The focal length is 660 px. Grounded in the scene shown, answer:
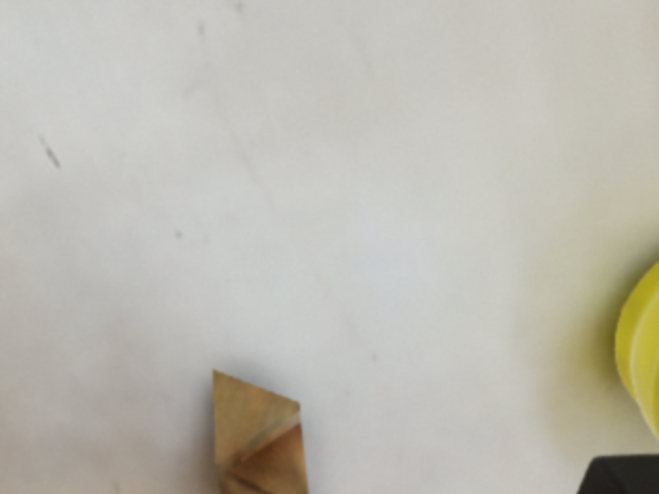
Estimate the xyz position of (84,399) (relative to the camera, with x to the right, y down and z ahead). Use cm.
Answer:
(-6.4, 3.9, 16.1)

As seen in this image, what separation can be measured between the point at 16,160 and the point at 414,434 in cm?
12.0

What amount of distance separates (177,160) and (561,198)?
0.292ft

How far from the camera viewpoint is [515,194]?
0.523 ft

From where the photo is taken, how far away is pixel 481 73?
0.495 ft

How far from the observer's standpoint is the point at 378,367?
0.550 ft

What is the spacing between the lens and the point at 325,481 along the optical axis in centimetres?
17.5

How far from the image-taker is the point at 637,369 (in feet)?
0.49

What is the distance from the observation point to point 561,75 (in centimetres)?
15.3

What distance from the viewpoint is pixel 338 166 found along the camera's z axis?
0.501 ft

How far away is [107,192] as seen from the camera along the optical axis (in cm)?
14.8

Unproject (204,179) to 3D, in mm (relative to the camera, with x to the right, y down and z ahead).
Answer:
(-30, -15, 150)

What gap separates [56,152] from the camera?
0.14m

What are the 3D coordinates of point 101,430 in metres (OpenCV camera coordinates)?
(-0.060, 0.048, 0.164)
